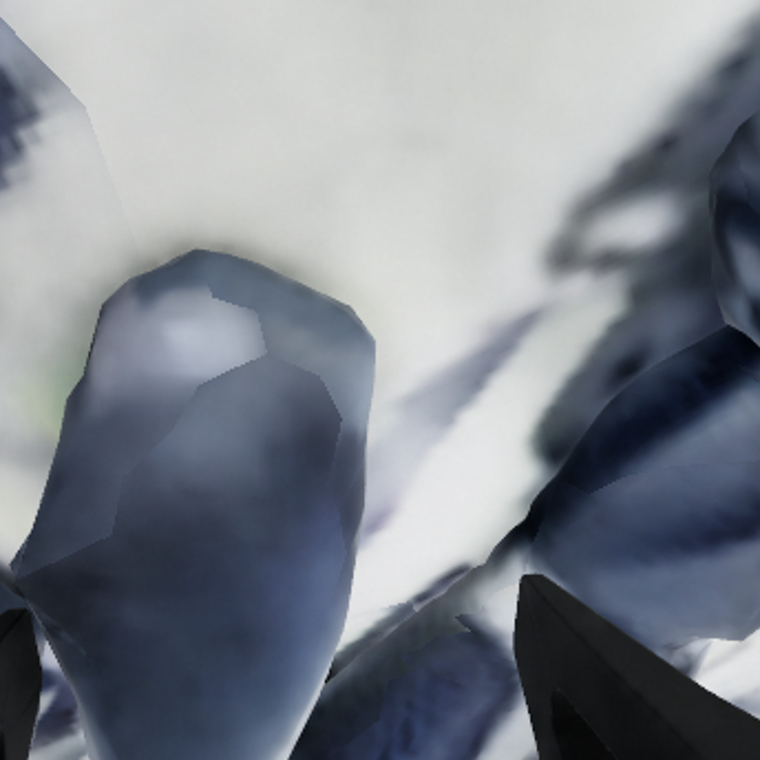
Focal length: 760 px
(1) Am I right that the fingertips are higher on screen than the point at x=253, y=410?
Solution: no
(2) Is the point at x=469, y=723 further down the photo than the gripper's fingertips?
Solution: yes
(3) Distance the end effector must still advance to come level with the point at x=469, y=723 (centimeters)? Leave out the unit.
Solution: 3.7
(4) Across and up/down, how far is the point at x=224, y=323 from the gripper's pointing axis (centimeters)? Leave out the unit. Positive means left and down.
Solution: (+0.6, -4.3)
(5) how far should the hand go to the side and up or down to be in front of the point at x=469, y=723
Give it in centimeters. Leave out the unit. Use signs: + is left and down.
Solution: (-4.3, +6.8)
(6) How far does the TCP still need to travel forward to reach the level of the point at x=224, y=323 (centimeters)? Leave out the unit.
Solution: 0.9
